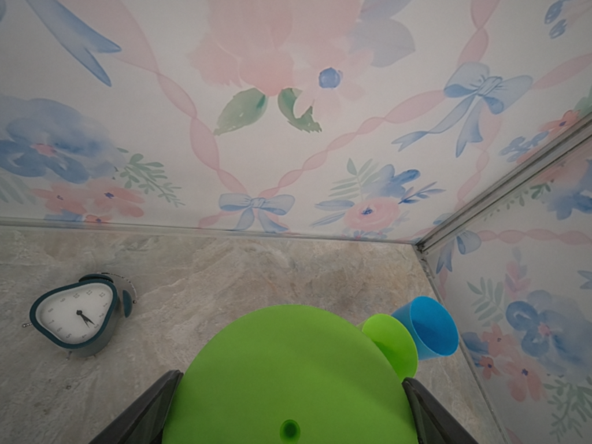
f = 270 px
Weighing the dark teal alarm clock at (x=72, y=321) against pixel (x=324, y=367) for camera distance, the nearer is pixel (x=324, y=367).
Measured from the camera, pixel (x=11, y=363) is 324 millimeters away.
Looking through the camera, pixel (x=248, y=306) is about 471 millimeters away.
